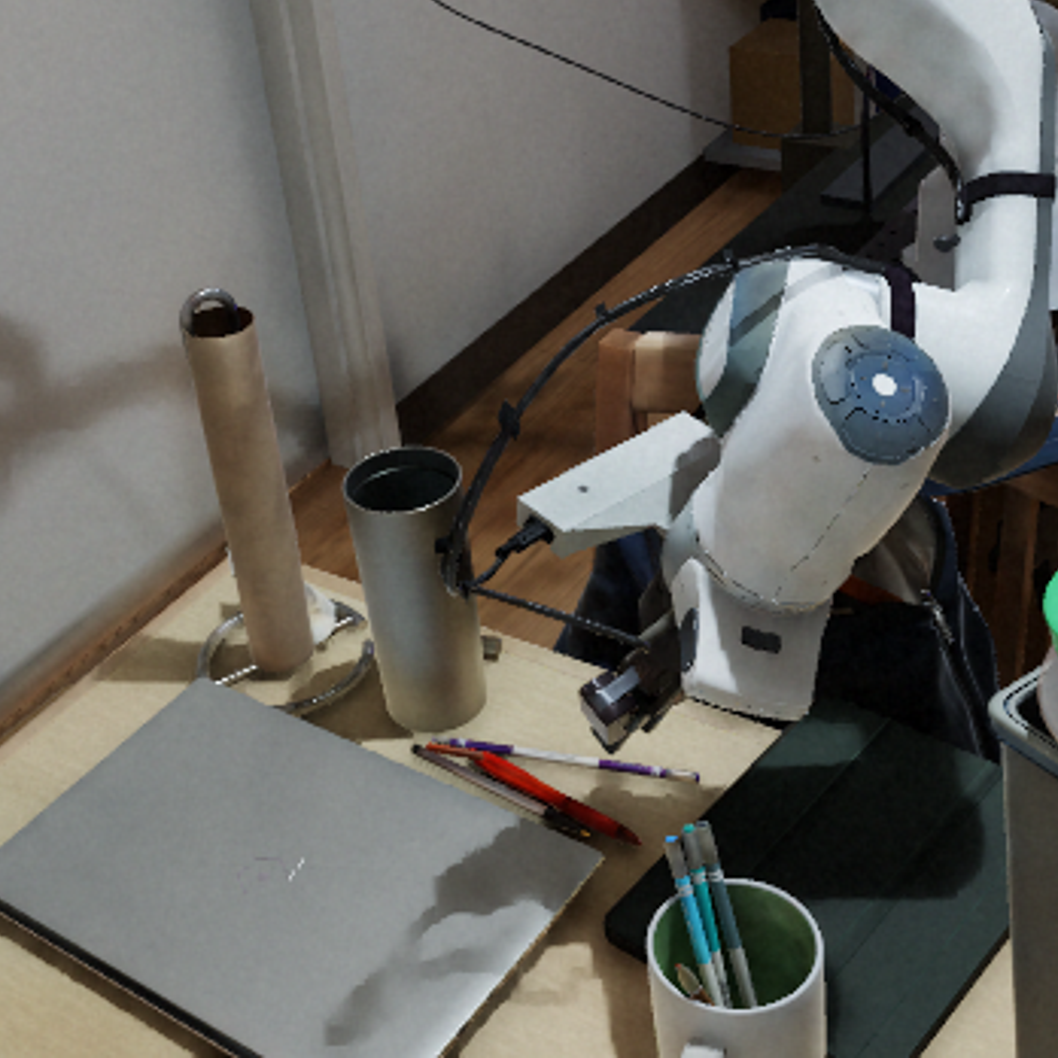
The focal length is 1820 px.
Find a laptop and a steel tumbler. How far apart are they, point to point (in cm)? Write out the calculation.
Laptop: at (351, 910), depth: about 110.4 cm
Steel tumbler: at (408, 624), depth: about 121.3 cm
Gap across the image: about 16.1 cm
Depth gap = 121.3 - 110.4 = 10.9 cm
Distance = sqrt(gap across the image^2 + depth gap^2) = sqrt(16.1^2 + 10.9^2) = 19.4 cm
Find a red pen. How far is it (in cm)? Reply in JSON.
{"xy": [560, 804], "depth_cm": 117.2}
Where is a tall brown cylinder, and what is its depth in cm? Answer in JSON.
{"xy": [241, 384], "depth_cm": 121.2}
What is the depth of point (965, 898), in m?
1.053
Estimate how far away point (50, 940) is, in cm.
112.7
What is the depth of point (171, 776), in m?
1.233
